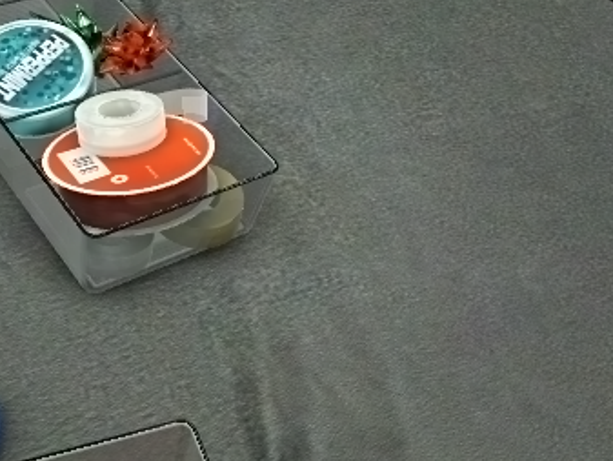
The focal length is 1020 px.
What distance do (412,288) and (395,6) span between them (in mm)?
325

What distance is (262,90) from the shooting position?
75.2 centimetres

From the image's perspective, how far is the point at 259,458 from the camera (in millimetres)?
536

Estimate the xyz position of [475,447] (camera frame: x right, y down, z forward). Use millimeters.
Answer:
(92, 118, 565)

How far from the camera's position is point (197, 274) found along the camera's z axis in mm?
615

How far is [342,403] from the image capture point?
0.570 meters

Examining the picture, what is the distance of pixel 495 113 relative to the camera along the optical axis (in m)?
0.785

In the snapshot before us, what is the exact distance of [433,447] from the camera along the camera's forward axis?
0.559 m

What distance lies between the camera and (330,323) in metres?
0.608

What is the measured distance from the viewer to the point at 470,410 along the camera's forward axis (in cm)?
58.2

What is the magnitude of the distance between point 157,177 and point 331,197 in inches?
5.87

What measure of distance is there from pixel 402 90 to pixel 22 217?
1.029 feet

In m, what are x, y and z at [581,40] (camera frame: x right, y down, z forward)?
(0.241, -0.166, 0.884)

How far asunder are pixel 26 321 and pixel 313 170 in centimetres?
22.7

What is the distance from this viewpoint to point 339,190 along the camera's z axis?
27.19 inches

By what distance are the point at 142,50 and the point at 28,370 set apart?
0.230 m

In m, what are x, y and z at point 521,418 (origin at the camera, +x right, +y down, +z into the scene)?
(0.121, 0.106, 0.584)
